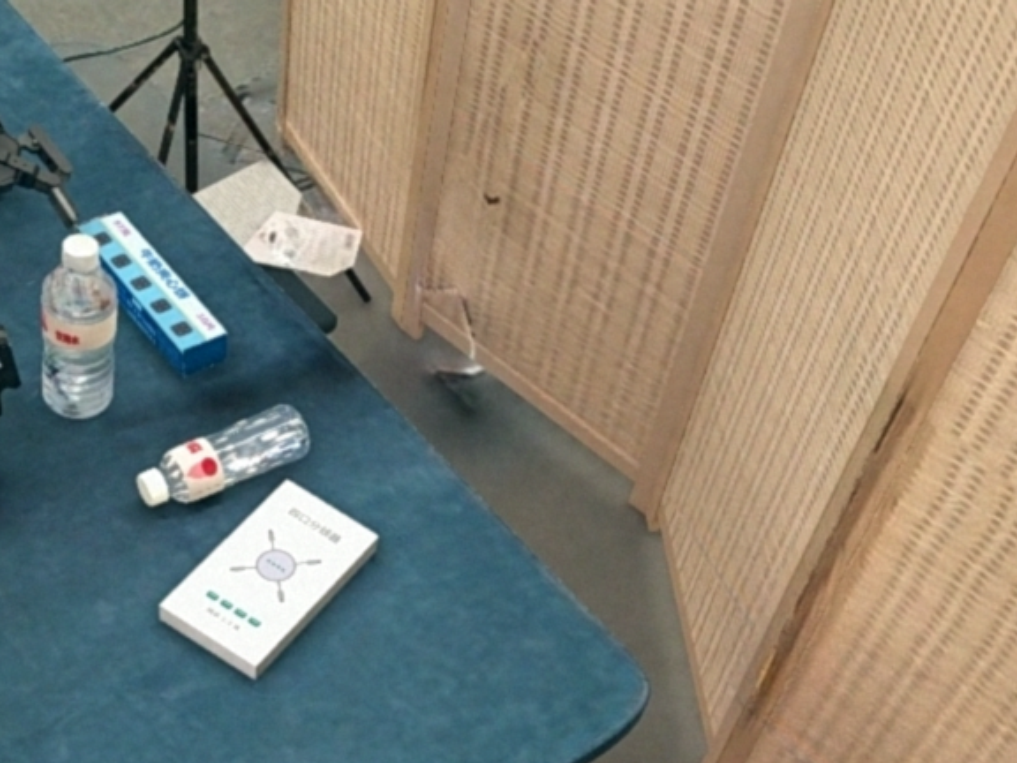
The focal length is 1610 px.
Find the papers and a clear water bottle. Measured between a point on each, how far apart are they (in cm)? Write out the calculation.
Papers: pixel (281, 248), depth ≈ 220.7 cm
Clear water bottle: pixel (76, 380), depth ≈ 156.7 cm
Offset in the image plane ≈ 25.2 cm
Depth offset = 220.7 − 156.7 = 64.0 cm
Total distance = √(offset in the image plane² + depth offset²) = √(25.2² + 64.0²) = 68.8 cm
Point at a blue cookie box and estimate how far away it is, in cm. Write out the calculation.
Position in the image: (193, 347)
Opposite edges: (127, 312), (174, 272)
Size in the image = √((174 − 127)² + (312 − 272)²) = 62 px
Actual size ≈ 6.6 cm
Distance from the camera = focal length × actual size ÷ size in the image = 1610 × 6.6 ÷ 62 = 171.4 cm
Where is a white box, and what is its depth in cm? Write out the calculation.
Position in the image: (308, 567)
Opposite edges: (227, 538), (312, 618)
Size in the image = √((312 − 227)² + (618 − 538)²) = 117 px
Actual size ≈ 11.4 cm
Distance from the camera = focal length × actual size ÷ size in the image = 1610 × 11.4 ÷ 117 = 156.9 cm
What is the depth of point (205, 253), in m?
1.79
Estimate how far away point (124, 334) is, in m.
1.70
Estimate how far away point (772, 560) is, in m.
2.07
